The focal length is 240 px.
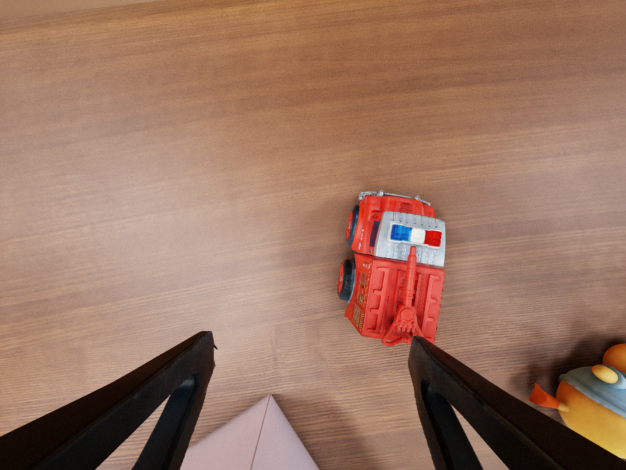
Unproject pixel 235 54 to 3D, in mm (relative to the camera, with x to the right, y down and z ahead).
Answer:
(-68, -156, 209)

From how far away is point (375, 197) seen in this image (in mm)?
172

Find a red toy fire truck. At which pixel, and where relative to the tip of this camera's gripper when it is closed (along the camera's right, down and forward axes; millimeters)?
(392,235), offset (46, -42, 45)

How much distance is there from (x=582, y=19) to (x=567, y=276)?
0.738 ft

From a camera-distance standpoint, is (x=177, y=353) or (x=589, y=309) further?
(x=589, y=309)

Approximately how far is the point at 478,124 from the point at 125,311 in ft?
1.13

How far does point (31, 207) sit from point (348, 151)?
0.28 m

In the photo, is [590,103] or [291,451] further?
[590,103]

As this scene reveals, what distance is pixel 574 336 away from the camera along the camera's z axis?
0.21m

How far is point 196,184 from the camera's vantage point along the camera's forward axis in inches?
8.18

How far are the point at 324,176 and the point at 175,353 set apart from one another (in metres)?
0.17

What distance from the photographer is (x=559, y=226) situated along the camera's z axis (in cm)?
20.8

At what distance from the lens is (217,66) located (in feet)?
0.69

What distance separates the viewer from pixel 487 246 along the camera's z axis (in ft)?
0.68

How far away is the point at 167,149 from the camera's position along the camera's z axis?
20.8 centimetres

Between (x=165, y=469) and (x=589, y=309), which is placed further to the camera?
(x=589, y=309)

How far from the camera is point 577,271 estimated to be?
0.682 ft

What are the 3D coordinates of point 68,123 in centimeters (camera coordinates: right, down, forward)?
(-21.1, -9.6, 20.8)
